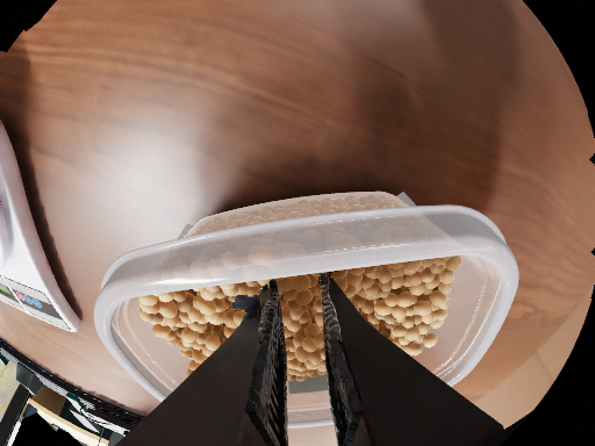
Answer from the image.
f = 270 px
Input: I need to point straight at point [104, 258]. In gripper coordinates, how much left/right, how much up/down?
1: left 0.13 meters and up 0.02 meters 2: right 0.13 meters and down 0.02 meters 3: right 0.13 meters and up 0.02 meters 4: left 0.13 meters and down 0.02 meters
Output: 4: left 0.13 meters and down 0.02 meters
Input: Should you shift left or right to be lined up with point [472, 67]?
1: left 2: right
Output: 2: right
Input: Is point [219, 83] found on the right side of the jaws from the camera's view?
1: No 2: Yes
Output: 1: No
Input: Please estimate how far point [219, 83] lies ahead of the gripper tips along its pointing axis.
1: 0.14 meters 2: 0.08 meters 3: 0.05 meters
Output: 3: 0.05 meters
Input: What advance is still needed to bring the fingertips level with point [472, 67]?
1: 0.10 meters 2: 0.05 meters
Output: 2: 0.05 meters
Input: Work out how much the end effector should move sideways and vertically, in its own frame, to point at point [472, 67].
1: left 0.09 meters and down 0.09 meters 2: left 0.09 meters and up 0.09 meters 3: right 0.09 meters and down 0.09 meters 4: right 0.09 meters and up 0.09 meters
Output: 4: right 0.09 meters and up 0.09 meters
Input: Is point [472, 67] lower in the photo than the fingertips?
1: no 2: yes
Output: 1: no
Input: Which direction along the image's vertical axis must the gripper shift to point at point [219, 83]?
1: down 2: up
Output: 2: up
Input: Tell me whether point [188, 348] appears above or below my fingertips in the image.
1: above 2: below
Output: 2: below
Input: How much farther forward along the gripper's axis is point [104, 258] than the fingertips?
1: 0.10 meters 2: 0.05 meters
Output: 2: 0.05 meters
